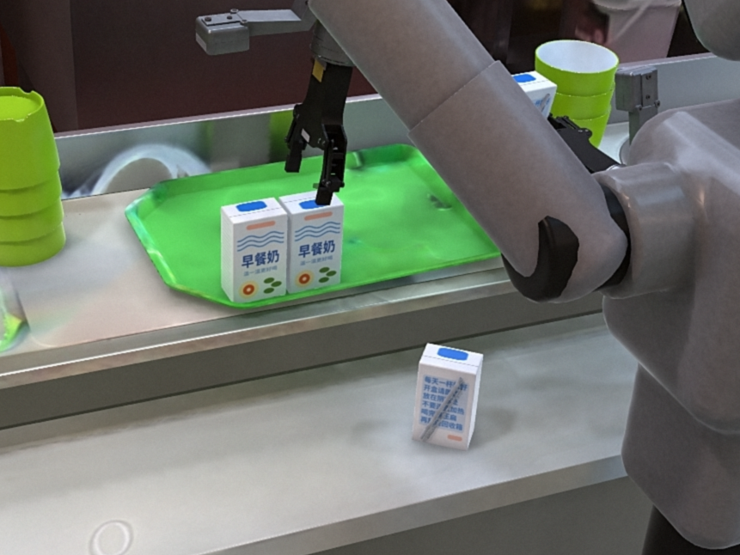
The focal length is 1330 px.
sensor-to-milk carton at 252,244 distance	4.7ft
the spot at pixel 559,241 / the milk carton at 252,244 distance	1.7ft
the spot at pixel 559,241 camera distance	3.2ft
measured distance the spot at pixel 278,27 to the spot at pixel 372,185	1.4ft
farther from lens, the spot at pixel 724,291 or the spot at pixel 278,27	The spot at pixel 278,27
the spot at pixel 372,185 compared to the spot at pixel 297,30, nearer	The spot at pixel 297,30
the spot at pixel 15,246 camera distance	4.9ft
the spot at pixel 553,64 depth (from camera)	5.8ft
